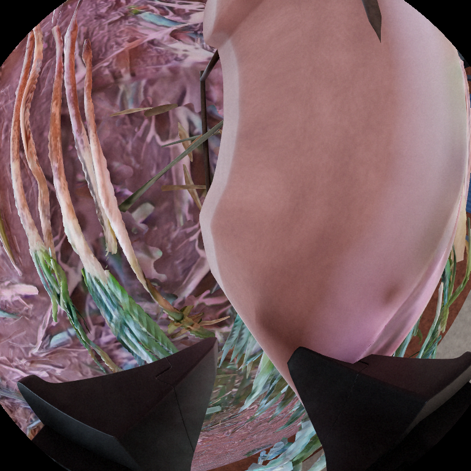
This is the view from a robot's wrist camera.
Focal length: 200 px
Forward distance along the gripper's pointing direction, fingertips to the long plant stalk @ (x=83, y=143)? Answer: 102 mm
In the left-right direction, how far is the long plant stalk @ (x=83, y=143) from the fingers? Answer: 194 mm left
In the wrist cam view, is the long plant stalk @ (x=83, y=143) up or down from where the gripper points, and by how much? Answer: 156 mm up
sideways move needed to align with the spot at (x=210, y=234)? Answer: 26 mm left
Which would be closer to the fingertips, the spot at (x=238, y=189) or the spot at (x=178, y=316)? Answer: The spot at (x=238, y=189)
Forward gap along the gripper's pointing direction between gripper tips and the spot at (x=210, y=234)? Answer: 68 mm
